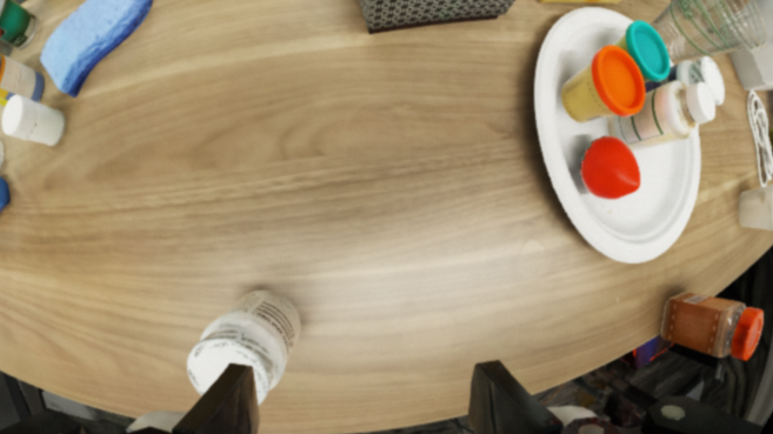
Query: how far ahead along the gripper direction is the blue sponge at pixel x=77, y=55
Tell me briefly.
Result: 4.1in more.
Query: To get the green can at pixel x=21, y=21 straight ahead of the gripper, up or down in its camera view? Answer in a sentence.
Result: Go up to aim at the green can at pixel x=21, y=21.
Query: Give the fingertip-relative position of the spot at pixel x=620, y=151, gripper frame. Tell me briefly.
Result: 7.0in to the right, 3.4in up and 3.3in forward, gripper frame.
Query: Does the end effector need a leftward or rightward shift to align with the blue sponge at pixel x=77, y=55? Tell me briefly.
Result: Going by the photo, left.
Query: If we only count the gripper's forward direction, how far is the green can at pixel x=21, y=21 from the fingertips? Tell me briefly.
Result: Close to 4.0in.
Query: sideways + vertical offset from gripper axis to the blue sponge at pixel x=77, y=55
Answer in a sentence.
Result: The sideways and vertical offset from the gripper's axis to the blue sponge at pixel x=77, y=55 is 9.2in to the left and 6.7in up.
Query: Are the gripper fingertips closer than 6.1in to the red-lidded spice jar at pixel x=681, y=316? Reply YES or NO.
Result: NO
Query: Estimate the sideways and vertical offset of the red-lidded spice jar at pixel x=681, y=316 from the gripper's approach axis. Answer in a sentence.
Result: The in-plane displacement from the gripper axis to the red-lidded spice jar at pixel x=681, y=316 amounts to 11.8in to the right and 2.4in down.
